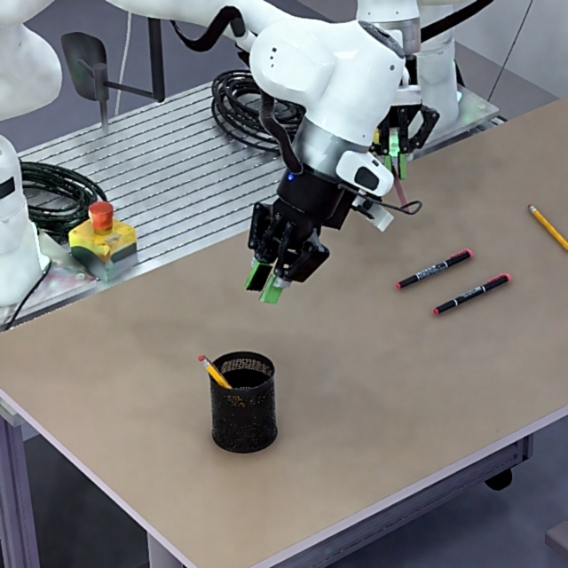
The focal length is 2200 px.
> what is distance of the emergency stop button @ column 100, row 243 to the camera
It's roughly 3.29 metres from the lens.
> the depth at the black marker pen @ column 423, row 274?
It's roughly 3.05 metres from the lens.
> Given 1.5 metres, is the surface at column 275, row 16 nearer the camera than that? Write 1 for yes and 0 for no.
0
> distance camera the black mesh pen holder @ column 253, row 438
Close to 2.74 metres.
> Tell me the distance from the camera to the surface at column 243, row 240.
I'd say 3.15 metres.
